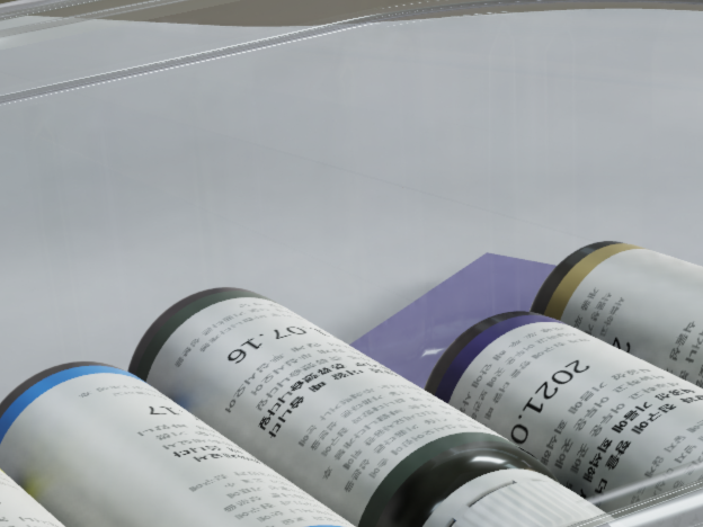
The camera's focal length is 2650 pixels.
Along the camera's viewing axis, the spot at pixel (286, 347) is 0.295 metres out.
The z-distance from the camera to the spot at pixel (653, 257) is 0.316 metres.
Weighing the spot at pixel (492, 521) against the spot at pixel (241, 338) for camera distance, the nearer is the spot at pixel (492, 521).
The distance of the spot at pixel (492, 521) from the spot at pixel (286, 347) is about 0.048 metres.
